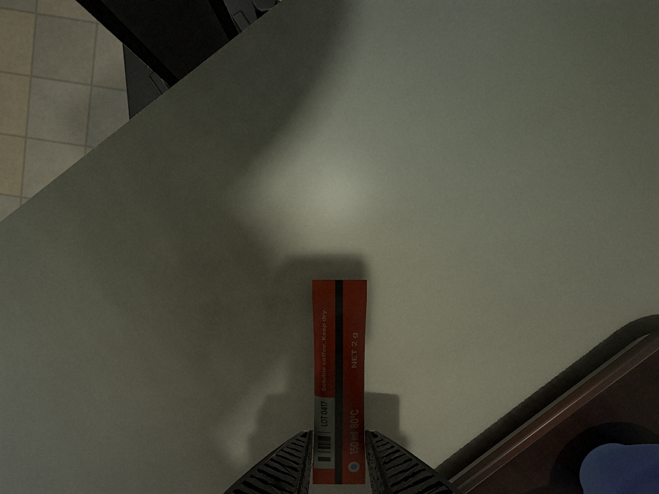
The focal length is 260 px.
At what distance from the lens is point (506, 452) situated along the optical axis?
148mm

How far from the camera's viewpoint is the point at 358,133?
6.23 inches

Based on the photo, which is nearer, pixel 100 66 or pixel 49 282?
pixel 49 282

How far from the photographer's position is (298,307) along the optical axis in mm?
164

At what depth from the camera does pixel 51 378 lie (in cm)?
16.6

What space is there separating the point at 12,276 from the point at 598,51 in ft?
1.261

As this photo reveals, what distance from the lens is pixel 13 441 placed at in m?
0.168

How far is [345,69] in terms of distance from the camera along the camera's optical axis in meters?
0.156

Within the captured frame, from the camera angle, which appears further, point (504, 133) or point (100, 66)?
point (100, 66)

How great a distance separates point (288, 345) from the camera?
0.165m

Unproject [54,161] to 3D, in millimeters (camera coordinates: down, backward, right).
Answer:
(-287, -875, -925)

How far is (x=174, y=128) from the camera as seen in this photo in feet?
0.518

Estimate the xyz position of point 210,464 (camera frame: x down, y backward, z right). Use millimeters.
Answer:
(142, -170, -77)

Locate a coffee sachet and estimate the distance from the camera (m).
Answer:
(331, 356), 0.118 m

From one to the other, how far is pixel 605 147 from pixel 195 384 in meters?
0.295

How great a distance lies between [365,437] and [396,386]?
5.2 cm

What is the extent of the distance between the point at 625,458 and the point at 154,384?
0.900 feet
